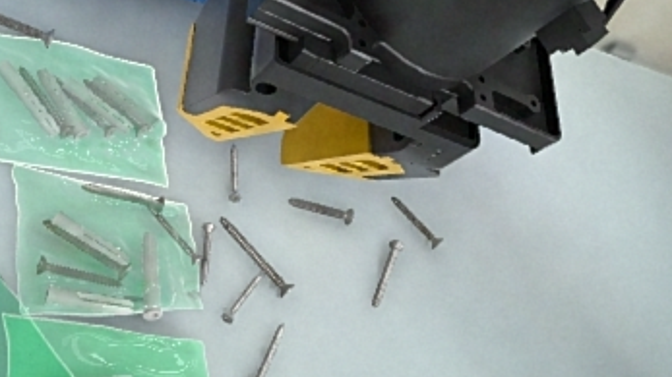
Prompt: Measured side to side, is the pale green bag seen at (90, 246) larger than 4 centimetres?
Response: Yep.

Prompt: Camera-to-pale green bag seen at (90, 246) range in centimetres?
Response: 22.0 centimetres.

